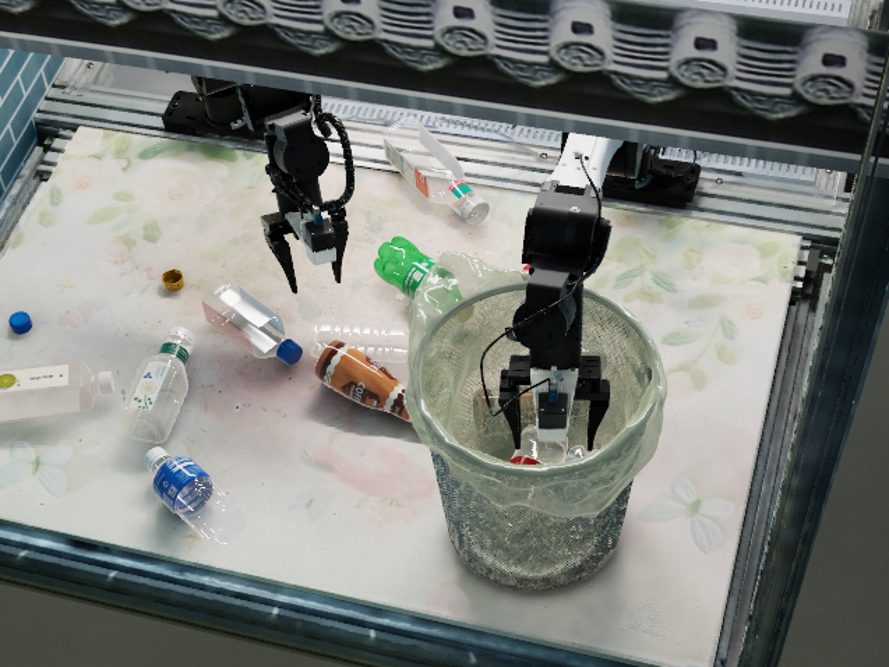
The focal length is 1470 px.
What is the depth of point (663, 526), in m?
1.782
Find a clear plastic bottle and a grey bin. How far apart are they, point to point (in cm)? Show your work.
Clear plastic bottle: at (228, 523), depth ≈ 179.6 cm
Grey bin: at (448, 493), depth ≈ 165.2 cm
Offset in the image plane ≈ 26.5 cm
Depth offset = 179.6 - 165.2 = 14.4 cm
Straight-line distance = √(offset in the image plane² + depth offset²) = √(26.5² + 14.4²) = 30.2 cm
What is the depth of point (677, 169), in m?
2.082
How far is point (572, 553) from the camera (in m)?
1.675
